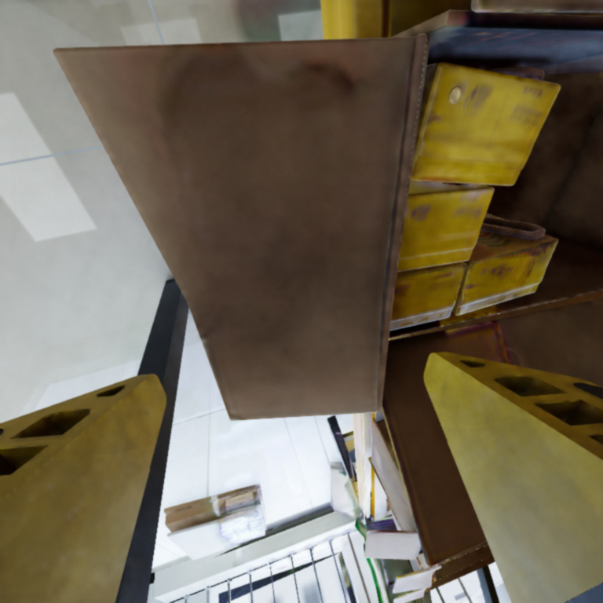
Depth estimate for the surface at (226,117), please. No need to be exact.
3 in
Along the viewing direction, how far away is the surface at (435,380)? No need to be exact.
4 in
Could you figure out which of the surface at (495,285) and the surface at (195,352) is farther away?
the surface at (195,352)
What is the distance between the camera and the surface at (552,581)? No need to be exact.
2 in
